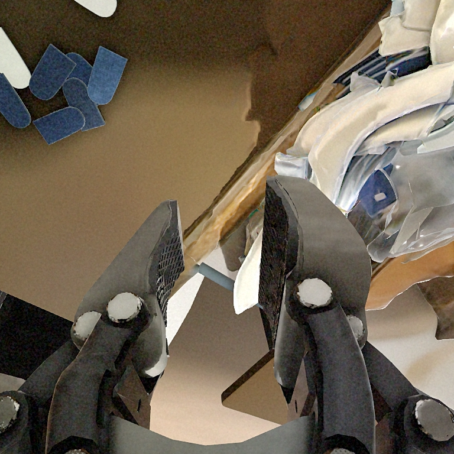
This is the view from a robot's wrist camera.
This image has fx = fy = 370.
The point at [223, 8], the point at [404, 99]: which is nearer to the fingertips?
point at [404, 99]
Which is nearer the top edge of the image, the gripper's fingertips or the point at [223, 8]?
the point at [223, 8]
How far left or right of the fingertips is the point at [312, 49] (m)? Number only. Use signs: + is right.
+0.063
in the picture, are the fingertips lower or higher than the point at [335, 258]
higher
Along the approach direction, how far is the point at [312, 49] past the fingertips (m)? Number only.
0.182
